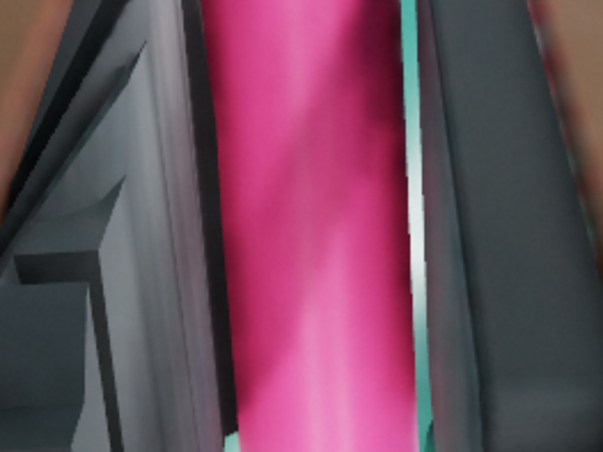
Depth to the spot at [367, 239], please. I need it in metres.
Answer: 0.066 m.
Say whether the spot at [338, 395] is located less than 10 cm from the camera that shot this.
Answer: yes
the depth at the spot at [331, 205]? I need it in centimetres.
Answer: Depth: 6.5 cm.
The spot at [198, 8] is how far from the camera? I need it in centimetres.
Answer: That's 6.4 cm.
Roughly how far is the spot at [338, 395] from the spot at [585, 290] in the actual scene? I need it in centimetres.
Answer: My estimate is 3.4 cm.
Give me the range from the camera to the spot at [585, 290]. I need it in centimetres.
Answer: Approximately 3.5 cm.
